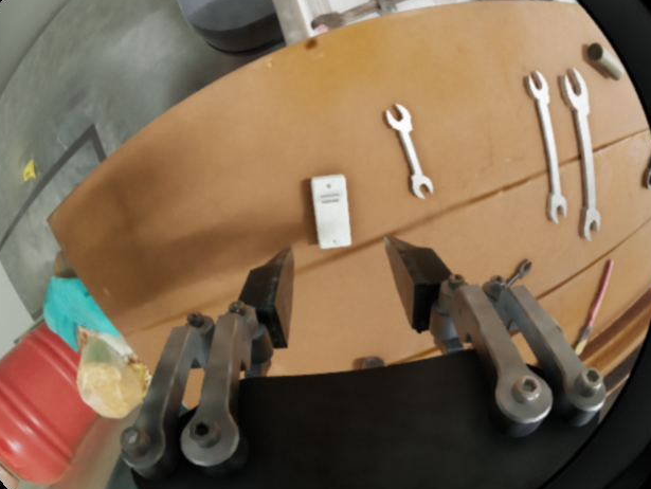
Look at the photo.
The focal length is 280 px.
(1) I need to know which is nearer the camera, the small spanner at [409, 147] or the pink paint brush at [602, 286].
Solution: the small spanner
(2) The yellowish plastic bag at [100, 381] is it farther from camera than the small rectangular box at [335, 218]? Reply YES or NO.
Solution: YES
(3) Length of the straight line joining the small spanner at [409, 147] and the bright medium spanner at [540, 94] in centimeters?
Solution: 12.9 centimeters
(4) Find out if the bright medium spanner at [540, 94] is farther than 9.3 centimeters from the camera
Reply YES or NO.
Solution: YES
(5) Let me know the depth of the grey spanner at [588, 166]. Report lengths in centimeters.
Solution: 17.1 centimeters
(6) Depth to point [51, 295], please. Report lengths in centimeters.
Solution: 30.4 centimeters
(7) Determine the distance from point [413, 325] to the yellowish plastic bag at [100, 381]. Report lengths in centimeters.
Solution: 37.4 centimeters
(8) Which sits in front relative to the camera, point [326, 6] or point [413, 325]?
Solution: point [413, 325]
